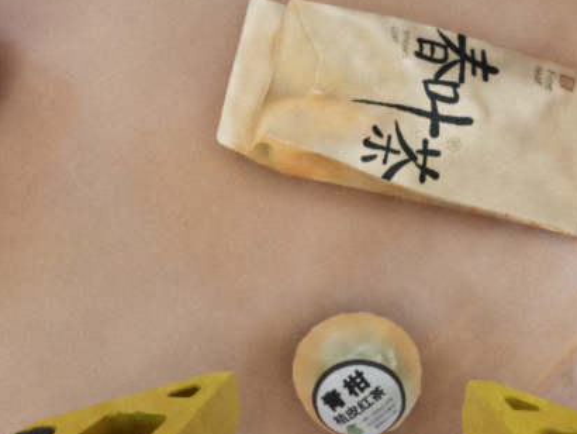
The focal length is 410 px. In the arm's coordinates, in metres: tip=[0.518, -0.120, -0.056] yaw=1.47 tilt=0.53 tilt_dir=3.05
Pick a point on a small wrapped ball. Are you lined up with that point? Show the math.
Small wrapped ball: at (379, 368)
Going straight down, the gripper lands at: (348, 383)
Offset right in the image ≈ 0.008 m
Offset up in the image ≈ 0.004 m
Image right, in the arm's axes = (cos(yaw), sin(yaw)) = (cos(1.47), sin(1.47)) = (0.101, 0.995)
Image up, in the arm's axes = (-sin(yaw), cos(yaw)) = (-0.995, 0.101)
Move = offset right × image right + offset up × image up = 0.008 × (0.101, 0.995) + 0.004 × (-0.995, 0.101) = (-0.003, 0.008) m
Target = tip + move = (0.518, -0.120) + (-0.003, 0.008) = (0.515, -0.112) m
Length of the move = √((-0.003)² + 0.008²) = 0.009 m
Lined up (within 0.02 m)? 0.009 < 0.02, so yes
